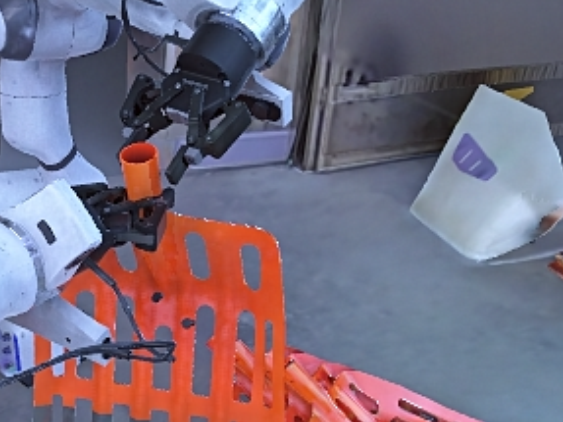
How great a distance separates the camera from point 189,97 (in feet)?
2.959

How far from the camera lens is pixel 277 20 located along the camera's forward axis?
937 millimetres

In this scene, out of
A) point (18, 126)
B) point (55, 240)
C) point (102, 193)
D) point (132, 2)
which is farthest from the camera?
point (18, 126)

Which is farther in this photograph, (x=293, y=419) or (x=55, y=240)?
(x=293, y=419)

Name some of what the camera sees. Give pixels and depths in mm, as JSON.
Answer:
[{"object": "off-white angular container", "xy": [501, 173], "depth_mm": 2244}]

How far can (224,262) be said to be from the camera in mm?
947

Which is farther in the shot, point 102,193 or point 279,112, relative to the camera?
point 279,112

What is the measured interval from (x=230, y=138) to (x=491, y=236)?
4.441 feet

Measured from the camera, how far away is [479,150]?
7.829ft

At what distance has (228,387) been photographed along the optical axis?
99.6 cm

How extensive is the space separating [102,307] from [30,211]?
0.318m

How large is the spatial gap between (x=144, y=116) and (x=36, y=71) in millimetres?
543

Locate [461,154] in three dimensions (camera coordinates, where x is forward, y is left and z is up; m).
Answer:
(2.421, -0.486, 0.151)

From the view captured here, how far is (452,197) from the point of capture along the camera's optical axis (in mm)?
2277

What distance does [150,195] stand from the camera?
87.3 centimetres

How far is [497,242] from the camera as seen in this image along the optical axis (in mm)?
2102

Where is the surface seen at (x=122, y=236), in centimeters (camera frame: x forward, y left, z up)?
(81.1, 15.2, -2.4)

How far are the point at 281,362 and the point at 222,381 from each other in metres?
0.089
